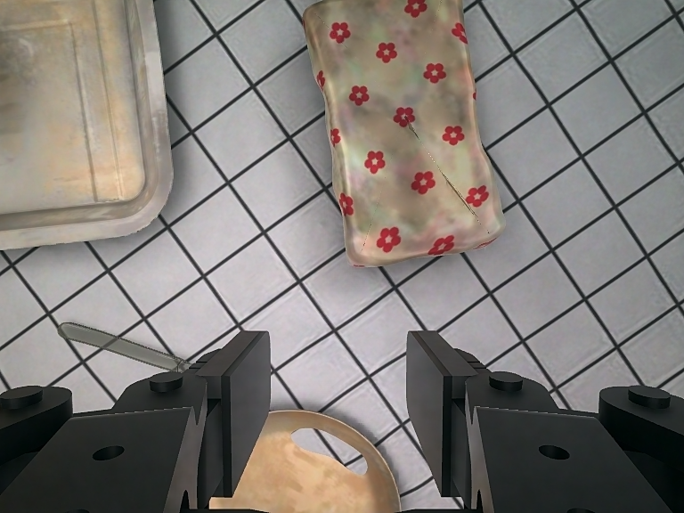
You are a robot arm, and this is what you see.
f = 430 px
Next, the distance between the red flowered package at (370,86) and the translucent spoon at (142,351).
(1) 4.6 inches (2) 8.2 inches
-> (2) 8.2 inches
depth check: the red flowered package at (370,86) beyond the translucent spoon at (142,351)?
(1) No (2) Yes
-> (1) No
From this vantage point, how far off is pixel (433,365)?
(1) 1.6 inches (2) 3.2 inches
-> (2) 3.2 inches
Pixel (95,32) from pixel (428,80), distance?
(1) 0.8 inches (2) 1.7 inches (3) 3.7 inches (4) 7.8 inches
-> (4) 7.8 inches
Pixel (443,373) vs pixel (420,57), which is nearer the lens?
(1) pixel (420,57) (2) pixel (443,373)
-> (2) pixel (443,373)
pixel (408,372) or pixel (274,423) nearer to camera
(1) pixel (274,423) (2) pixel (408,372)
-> (2) pixel (408,372)
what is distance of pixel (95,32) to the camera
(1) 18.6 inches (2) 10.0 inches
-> (2) 10.0 inches
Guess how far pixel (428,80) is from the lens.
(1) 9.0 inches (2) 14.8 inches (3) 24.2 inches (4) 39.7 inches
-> (1) 9.0 inches
